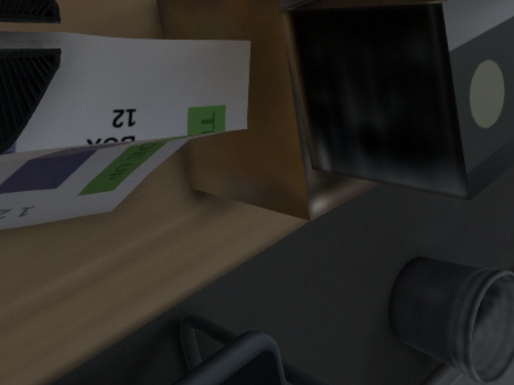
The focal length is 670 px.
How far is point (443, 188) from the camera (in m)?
0.249
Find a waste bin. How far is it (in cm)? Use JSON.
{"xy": [466, 333], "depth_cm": 155.0}
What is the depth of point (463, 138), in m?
0.237
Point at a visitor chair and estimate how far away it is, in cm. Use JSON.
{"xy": [212, 384], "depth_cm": 93.6}
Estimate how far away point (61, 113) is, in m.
0.214
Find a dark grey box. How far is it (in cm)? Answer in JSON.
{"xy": [386, 89], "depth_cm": 25.3}
